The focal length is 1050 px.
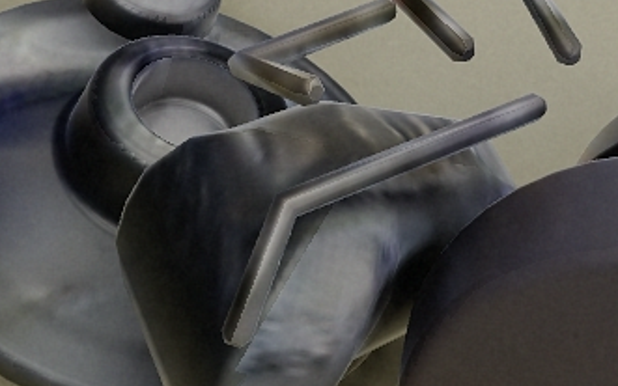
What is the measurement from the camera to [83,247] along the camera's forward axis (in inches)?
5.15

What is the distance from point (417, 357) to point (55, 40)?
0.250ft

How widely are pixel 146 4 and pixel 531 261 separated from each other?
3.17 inches

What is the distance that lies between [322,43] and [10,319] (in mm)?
49

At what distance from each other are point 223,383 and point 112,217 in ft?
0.136

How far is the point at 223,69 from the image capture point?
0.141m

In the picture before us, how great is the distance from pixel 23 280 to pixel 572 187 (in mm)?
65

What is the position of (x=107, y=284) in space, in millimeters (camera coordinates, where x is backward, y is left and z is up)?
(-129, 24, -11)

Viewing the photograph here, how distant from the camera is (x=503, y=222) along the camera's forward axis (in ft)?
0.337

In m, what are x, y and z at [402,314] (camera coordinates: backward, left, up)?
(-0.119, -0.011, -0.014)

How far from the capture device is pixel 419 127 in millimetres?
116

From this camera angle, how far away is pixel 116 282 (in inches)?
5.09

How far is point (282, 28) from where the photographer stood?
0.588 feet

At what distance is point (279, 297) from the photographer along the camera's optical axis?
3.76 inches

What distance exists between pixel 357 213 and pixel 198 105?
5.1 cm

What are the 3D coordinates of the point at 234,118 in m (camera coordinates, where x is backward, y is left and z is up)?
(-0.145, 0.010, 0.010)

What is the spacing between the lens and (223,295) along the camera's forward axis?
0.099 m

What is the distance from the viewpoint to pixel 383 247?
0.103 meters
